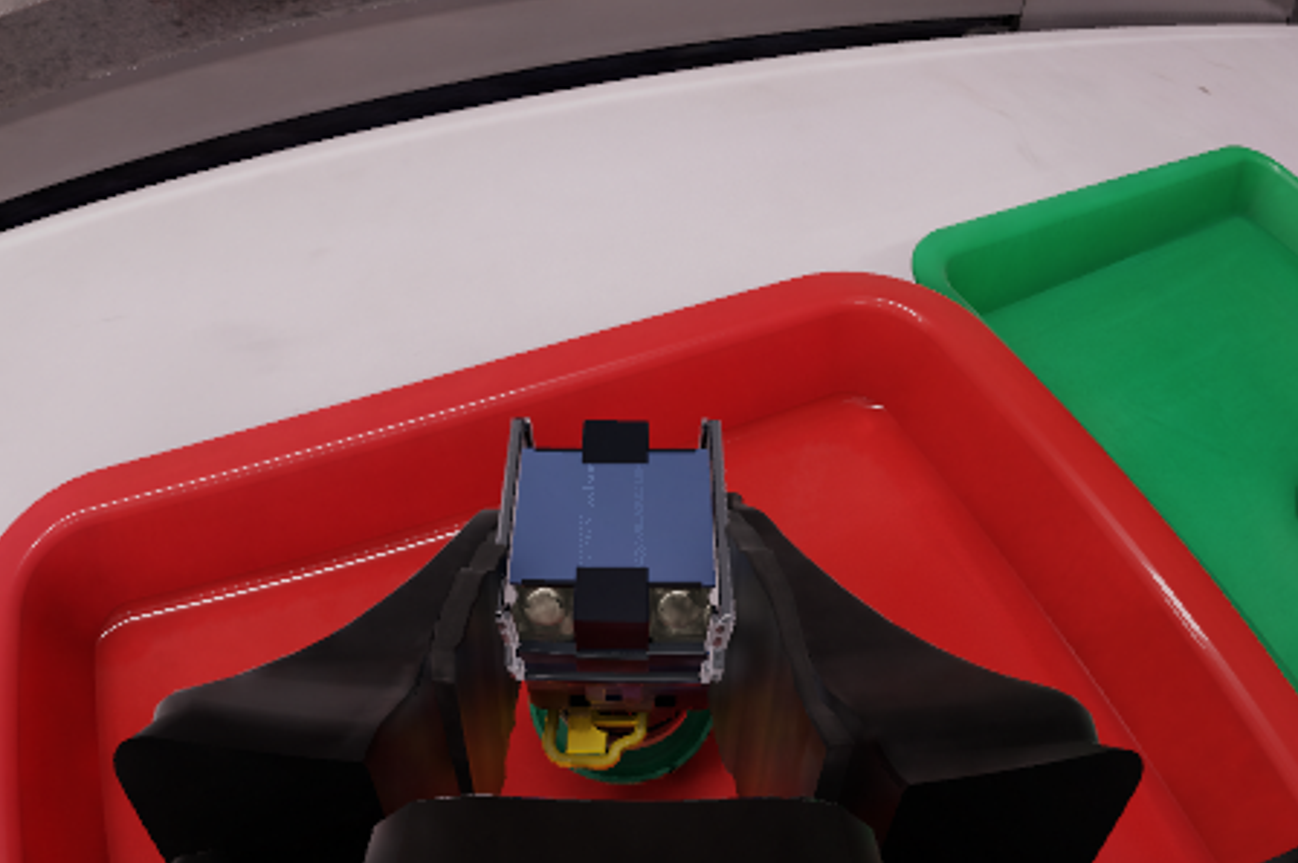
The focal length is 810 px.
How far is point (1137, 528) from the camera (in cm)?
14.8
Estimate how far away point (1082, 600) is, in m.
0.156
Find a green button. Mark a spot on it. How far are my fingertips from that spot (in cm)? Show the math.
Where the fingertips would meet: pixel (614, 547), depth ≈ 12.0 cm
Green button: pixel (621, 534), depth ≈ 9.8 cm
Ahead = object depth - fingertip depth = 9.8 - 12.0 = -2.2 cm
Right of the fingertips ≈ 0.1 cm
Down from the fingertips ≈ -0.8 cm
Distance = √(ahead² + right² + down²) = √((-2.2)² + 0.1² + (-0.8)²) = 2.3 cm
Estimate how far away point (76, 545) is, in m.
0.155
